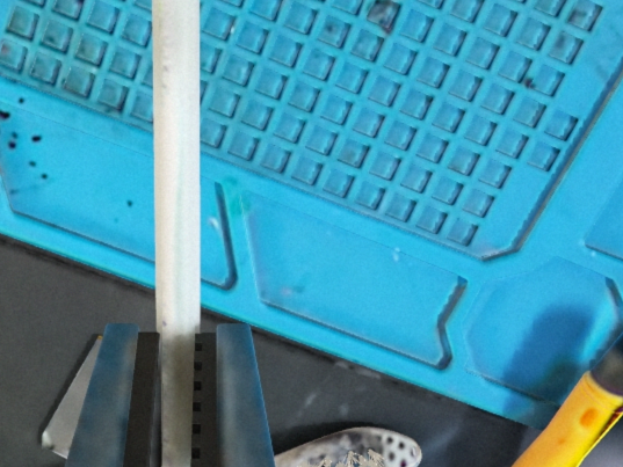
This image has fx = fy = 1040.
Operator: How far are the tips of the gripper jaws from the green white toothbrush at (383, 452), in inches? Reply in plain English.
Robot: Approximately 6 inches.
